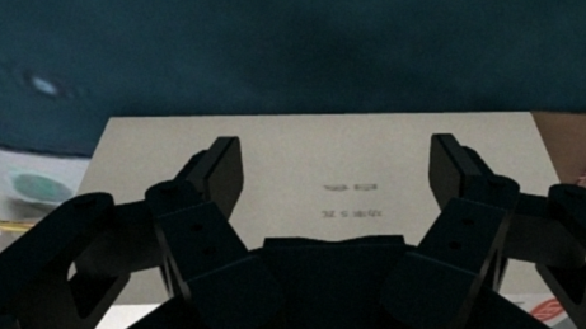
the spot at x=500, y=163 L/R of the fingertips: right
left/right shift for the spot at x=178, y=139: left 7.1 centimetres
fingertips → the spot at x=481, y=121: 7.7 centimetres
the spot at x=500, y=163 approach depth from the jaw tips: 1.5 centimetres
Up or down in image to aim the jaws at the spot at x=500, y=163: down
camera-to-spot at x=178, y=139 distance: 18.2 centimetres
